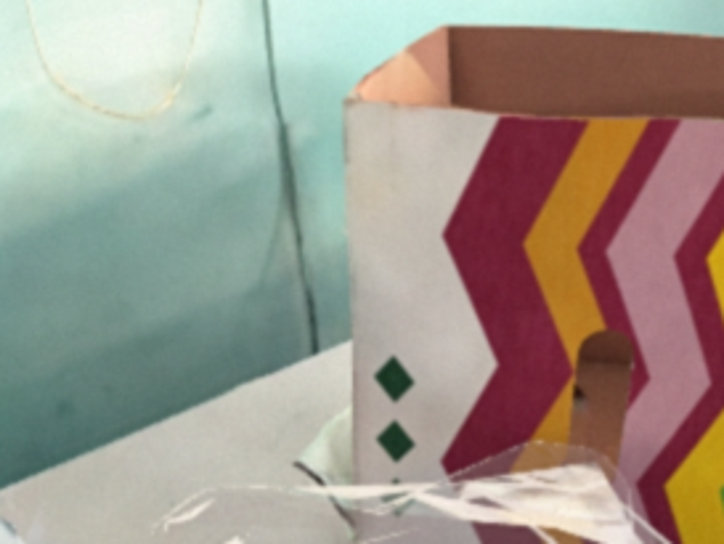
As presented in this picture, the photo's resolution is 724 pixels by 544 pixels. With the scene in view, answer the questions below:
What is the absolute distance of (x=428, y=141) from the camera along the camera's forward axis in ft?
1.027

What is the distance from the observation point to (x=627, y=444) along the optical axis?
346 millimetres

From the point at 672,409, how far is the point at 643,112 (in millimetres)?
321

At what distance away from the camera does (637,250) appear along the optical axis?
305 millimetres

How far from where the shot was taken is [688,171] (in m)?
0.285

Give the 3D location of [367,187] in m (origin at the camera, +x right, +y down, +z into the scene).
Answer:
(0.002, -0.036, 0.331)

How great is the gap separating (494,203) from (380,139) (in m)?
0.053

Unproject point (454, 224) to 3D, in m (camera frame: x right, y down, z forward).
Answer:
(0.038, -0.020, 0.324)

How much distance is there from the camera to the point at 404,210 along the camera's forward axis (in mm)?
330

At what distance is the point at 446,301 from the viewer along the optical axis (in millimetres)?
342

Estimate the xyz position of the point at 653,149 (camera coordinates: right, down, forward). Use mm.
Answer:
(111, -47, 286)

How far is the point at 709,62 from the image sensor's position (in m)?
0.551

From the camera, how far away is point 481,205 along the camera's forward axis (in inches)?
12.45

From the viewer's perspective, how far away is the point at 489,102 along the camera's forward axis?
60.8cm

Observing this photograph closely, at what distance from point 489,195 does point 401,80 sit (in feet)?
0.510

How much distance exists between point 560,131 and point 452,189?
0.051m
